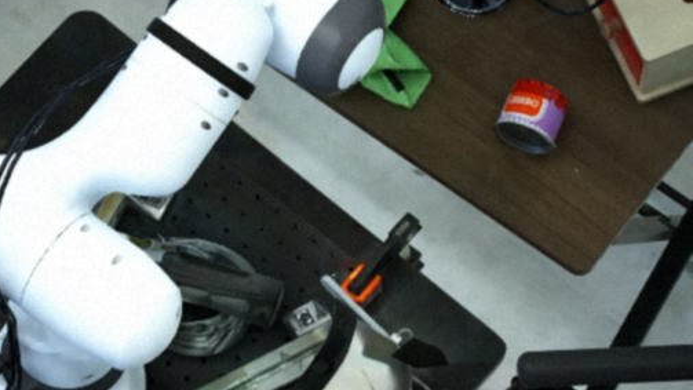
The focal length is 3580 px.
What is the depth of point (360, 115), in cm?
386.5
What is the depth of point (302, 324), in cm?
368.4
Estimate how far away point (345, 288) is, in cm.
369.8
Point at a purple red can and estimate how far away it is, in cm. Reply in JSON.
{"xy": [536, 108], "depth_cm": 379.5}
